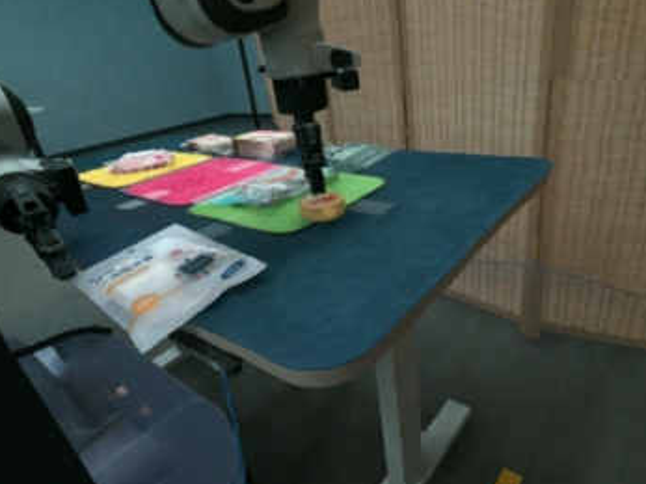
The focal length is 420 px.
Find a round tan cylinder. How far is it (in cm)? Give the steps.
Position in the image: (308, 203)
Endpoints: (297, 206), (345, 206)
Apparent span = 345 - 297 = 48 px
True span: about 7.6 cm
Depth = focal length * true span / apparent span = 420 * 7.6 / 48 = 66.5 cm
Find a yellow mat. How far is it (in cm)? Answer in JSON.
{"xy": [196, 159], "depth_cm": 117.6}
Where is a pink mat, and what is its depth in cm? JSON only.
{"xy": [224, 168], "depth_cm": 104.6}
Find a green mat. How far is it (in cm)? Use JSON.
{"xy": [285, 222], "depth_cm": 68.0}
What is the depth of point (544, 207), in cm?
124.3
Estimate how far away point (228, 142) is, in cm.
123.5
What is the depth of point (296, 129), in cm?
60.5
